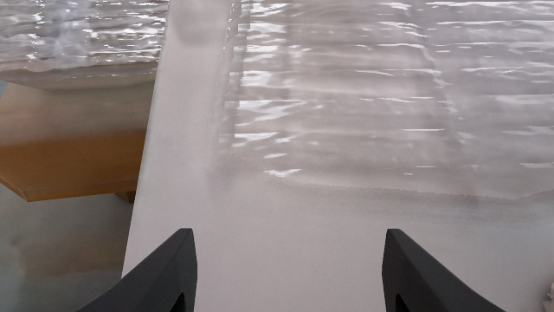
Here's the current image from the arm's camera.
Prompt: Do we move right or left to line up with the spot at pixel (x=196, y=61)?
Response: left

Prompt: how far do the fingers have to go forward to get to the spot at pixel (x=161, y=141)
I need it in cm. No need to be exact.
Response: 24 centimetres

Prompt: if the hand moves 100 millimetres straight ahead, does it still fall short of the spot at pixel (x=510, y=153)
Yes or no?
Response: yes

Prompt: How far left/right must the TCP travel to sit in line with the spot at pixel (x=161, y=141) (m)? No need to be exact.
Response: 0.09 metres to the left

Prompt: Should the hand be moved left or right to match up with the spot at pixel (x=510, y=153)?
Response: right

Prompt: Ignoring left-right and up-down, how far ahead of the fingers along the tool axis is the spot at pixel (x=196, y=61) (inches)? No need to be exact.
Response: 13 inches

